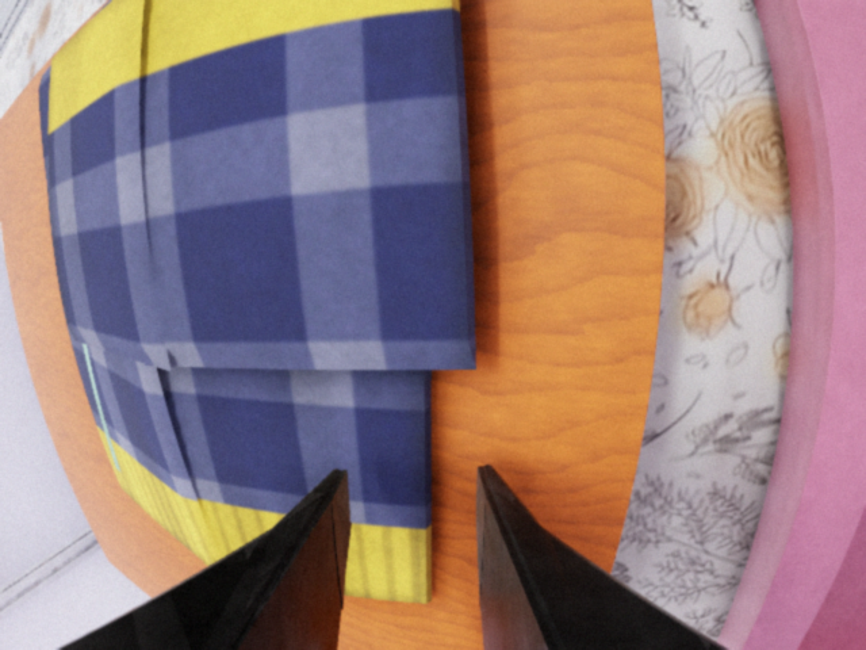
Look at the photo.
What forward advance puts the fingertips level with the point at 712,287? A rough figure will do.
4 cm.

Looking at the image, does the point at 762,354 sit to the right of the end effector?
Yes.

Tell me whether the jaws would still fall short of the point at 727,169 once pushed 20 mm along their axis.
Yes.

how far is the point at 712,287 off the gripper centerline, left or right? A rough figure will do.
Right 10 cm.

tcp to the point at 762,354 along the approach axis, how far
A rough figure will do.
4 cm.

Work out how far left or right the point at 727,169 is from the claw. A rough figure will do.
Right 10 cm.

